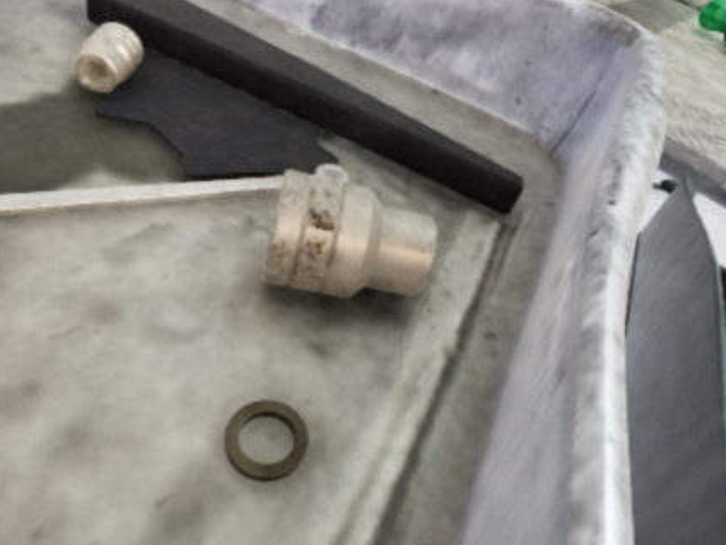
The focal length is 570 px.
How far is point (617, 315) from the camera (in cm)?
8.5
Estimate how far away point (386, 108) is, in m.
0.222
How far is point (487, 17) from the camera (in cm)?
25.5
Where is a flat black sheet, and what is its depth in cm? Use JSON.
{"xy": [204, 134], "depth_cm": 19.8}
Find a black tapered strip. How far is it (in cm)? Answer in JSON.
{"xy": [250, 74], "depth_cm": 22.2}
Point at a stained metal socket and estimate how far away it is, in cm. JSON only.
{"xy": [316, 240], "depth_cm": 13.9}
